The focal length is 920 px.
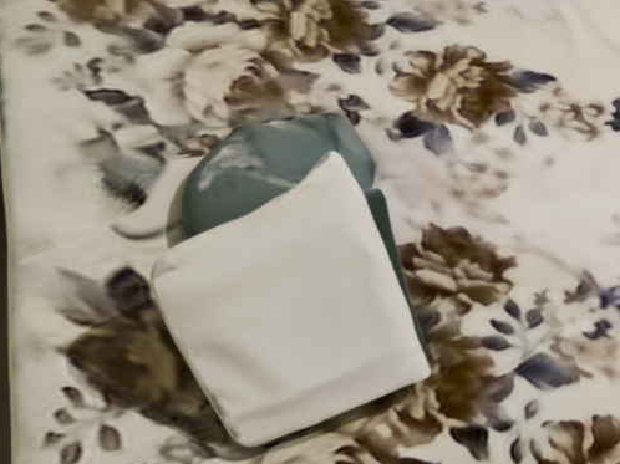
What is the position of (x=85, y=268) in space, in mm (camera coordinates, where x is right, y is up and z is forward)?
(-271, -44, 1105)

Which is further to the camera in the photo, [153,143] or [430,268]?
[153,143]

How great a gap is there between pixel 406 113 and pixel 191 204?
338mm

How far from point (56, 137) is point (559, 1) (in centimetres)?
76.8

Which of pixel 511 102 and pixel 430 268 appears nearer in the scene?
pixel 430 268

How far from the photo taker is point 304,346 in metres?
0.970

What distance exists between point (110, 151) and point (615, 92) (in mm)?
697

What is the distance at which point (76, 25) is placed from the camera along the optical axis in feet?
4.389

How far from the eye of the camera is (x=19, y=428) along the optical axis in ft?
3.304

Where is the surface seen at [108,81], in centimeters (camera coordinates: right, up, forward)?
(-28.1, 21.0, 128.0)

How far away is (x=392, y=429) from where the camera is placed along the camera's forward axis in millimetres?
1000

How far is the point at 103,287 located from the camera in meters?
1.091

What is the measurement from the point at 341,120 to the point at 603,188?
350 mm

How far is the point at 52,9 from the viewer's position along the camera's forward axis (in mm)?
1358

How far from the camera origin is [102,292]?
1.088 m

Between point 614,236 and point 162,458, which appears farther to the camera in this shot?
point 614,236

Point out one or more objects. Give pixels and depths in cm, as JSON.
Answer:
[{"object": "folded white cloth", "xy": [294, 341], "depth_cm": 96.8}]

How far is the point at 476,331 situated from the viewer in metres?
1.069
